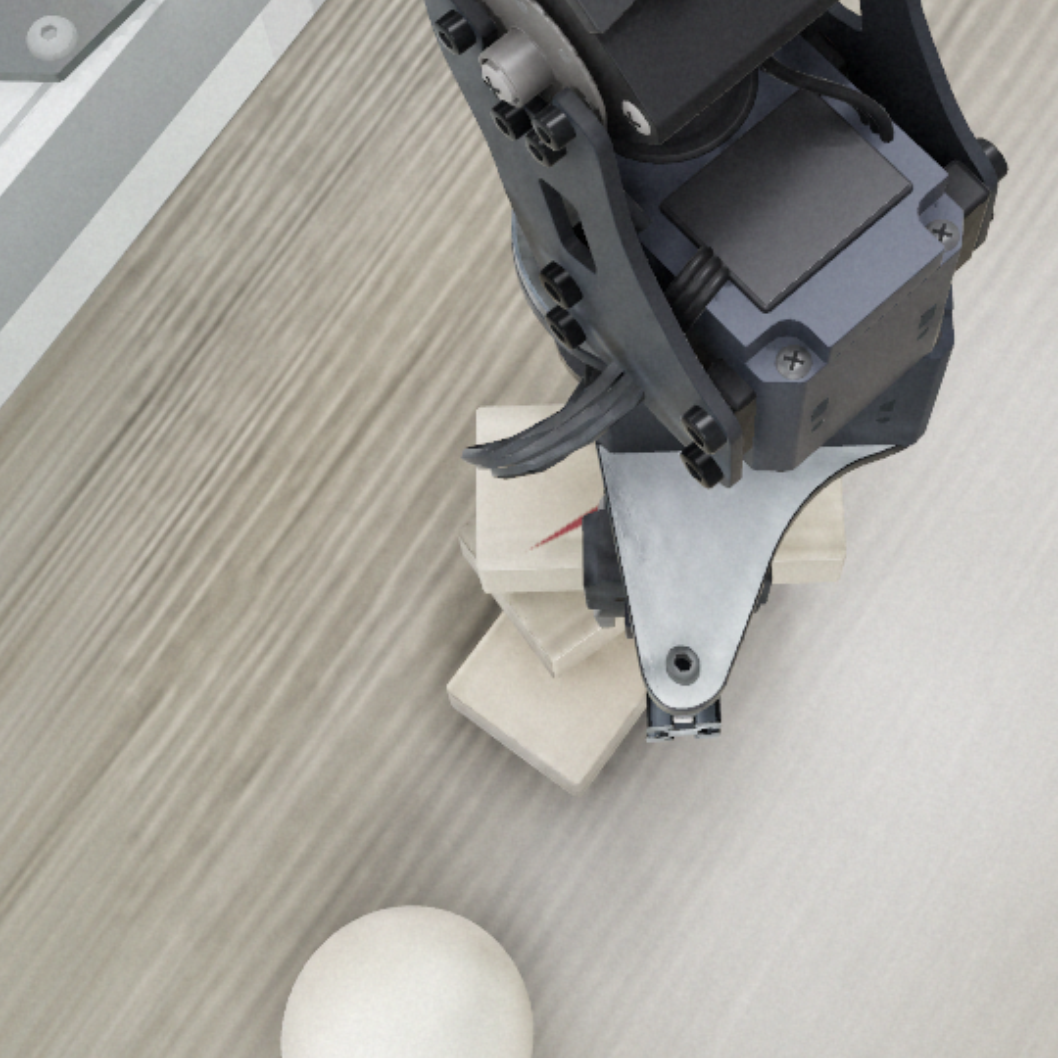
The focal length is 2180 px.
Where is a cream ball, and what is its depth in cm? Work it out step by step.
Pixel: (394, 1019)
Edges: (282, 1037), (532, 1037)
Size in pixels = 532 - 282 = 250 px
Actual size: about 4.0 cm
Depth = focal length * actual size / size in pixels = 2180 * 4.0 / 250 = 34.9 cm
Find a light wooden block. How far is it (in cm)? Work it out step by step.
Pixel: (565, 741)
Edges: (488, 632), (626, 734)
Size in pixels = sqrt((626 - 488)^2 + (734 - 632)^2) = 172 px
Actual size: about 3.1 cm
Depth = focal length * actual size / size in pixels = 2180 * 3.1 / 172 = 39.3 cm
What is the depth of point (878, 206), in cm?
23.1
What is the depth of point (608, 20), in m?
0.193
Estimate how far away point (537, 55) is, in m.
0.205
